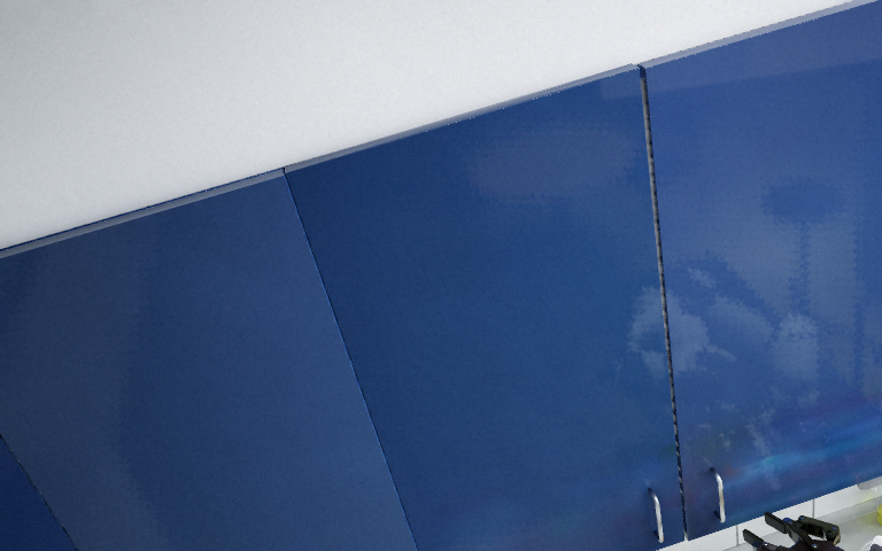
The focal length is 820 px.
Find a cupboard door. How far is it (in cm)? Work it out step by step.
Location: (458, 294)
Edge pixels: (361, 390), (661, 301)
Size in pixels = √((661 - 361)² + (390 - 301)²) = 313 px
True size ≈ 42.7 cm
Distance = focal length · true size / size in pixels = 820 · 42.7 / 313 = 111.9 cm
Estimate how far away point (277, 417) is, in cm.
108.2
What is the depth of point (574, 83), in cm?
95.8
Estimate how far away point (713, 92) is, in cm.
98.8
